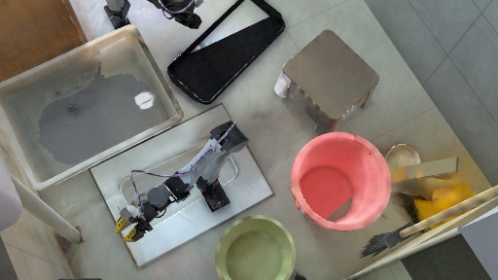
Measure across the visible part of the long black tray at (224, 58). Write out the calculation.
True span ~ 54.6 cm
Opposite edges: (182, 91), (269, 4)
Apparent span = sqrt((269 - 182)**2 + (91 - 4)**2) = 123 px
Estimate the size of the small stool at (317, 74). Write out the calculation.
True span ~ 31.8 cm
Opposite edges: (295, 53), (354, 110)
Apparent span = sqrt((354 - 295)**2 + (110 - 53)**2) = 82 px
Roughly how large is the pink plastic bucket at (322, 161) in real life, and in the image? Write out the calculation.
True span ~ 35.3 cm
Opposite edges: (298, 153), (384, 210)
Apparent span = sqrt((384 - 298)**2 + (210 - 153)**2) = 103 px
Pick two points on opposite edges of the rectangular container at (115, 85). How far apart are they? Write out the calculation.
True span ~ 61.1 cm
Opposite edges: (9, 142), (159, 68)
Apparent span = sqrt((159 - 9)**2 + (142 - 68)**2) = 167 px
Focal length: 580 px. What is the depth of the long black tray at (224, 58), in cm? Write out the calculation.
Depth = focal length * true span / apparent span = 580 * 54.6 / 123 = 257.5 cm
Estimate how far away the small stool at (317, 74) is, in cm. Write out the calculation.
Depth = focal length * true span / apparent span = 580 * 31.8 / 82 = 224.9 cm
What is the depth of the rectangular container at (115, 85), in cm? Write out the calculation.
Depth = focal length * true span / apparent span = 580 * 61.1 / 167 = 212.2 cm
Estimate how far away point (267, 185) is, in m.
2.27
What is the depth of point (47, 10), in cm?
201.8
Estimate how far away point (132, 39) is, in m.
2.31
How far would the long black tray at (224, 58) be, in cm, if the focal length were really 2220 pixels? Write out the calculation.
Depth = focal length * true span / apparent span = 2220 * 54.6 / 123 = 985.5 cm
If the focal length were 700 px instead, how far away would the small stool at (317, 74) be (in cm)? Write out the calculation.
Depth = focal length * true span / apparent span = 700 * 31.8 / 82 = 271.5 cm
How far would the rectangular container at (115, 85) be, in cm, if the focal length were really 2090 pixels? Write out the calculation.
Depth = focal length * true span / apparent span = 2090 * 61.1 / 167 = 764.7 cm
